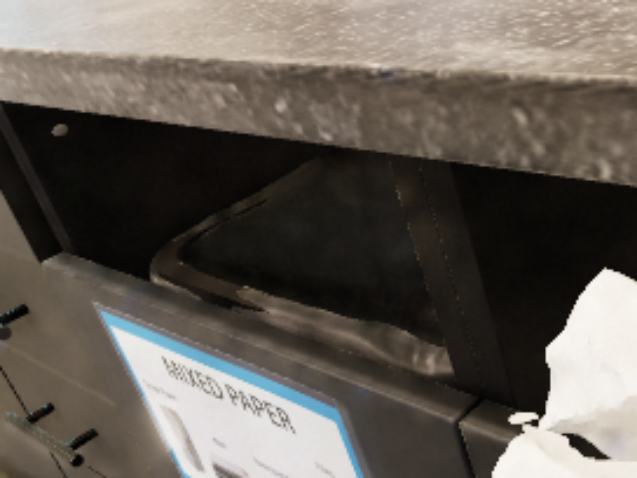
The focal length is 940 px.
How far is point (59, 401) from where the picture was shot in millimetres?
1008

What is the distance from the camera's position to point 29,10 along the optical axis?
2.340ft

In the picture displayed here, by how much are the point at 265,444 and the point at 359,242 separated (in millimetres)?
293

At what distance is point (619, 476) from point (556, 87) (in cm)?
11.5

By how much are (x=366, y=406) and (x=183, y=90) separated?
0.181m

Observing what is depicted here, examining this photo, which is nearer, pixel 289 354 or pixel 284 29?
pixel 284 29

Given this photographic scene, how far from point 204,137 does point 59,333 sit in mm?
209

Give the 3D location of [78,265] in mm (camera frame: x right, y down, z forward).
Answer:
(-172, 22, 768)

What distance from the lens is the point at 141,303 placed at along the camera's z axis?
26.51 inches

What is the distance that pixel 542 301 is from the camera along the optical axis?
432 millimetres

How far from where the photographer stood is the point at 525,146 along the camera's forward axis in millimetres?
293

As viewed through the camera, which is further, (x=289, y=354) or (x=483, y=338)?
(x=289, y=354)

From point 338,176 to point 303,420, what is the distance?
34.6 centimetres

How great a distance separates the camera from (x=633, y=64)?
257 mm

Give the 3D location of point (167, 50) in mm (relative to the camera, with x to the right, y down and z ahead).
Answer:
(-64, -84, 456)

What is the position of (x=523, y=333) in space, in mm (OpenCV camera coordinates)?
(94, 44, 427)

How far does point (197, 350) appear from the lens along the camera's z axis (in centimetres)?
63.9

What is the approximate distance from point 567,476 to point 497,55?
0.494ft

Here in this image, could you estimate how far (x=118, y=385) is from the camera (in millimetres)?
813

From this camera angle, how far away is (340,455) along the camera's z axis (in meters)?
0.552
